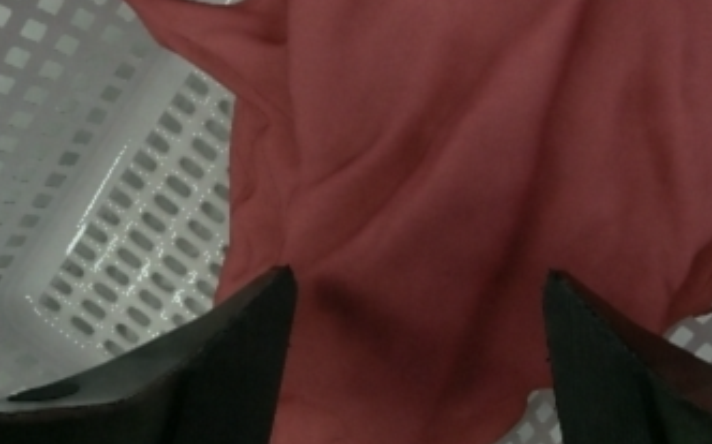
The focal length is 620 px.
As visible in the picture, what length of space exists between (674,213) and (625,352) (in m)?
0.094

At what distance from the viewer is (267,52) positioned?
0.587 feet

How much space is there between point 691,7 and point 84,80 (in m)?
0.238

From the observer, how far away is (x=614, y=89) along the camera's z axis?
167 millimetres

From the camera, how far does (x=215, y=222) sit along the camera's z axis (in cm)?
28.0

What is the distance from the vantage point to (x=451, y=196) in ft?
0.514

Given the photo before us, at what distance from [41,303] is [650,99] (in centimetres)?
26.5

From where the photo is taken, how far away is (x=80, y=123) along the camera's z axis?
0.259 metres

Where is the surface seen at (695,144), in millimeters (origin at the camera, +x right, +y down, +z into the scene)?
(92, -21, 163)

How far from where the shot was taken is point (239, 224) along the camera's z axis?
21.8 cm

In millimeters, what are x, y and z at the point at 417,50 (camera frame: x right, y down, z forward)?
(17, -44, 167)

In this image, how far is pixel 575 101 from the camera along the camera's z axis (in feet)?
0.553

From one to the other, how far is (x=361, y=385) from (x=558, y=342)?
0.205ft

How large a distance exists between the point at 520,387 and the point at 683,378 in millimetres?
128

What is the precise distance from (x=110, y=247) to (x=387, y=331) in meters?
0.167

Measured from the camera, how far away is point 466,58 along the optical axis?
16.8cm

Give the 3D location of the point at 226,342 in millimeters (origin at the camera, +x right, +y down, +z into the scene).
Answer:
(-21, 20, 105)

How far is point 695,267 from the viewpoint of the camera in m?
0.184
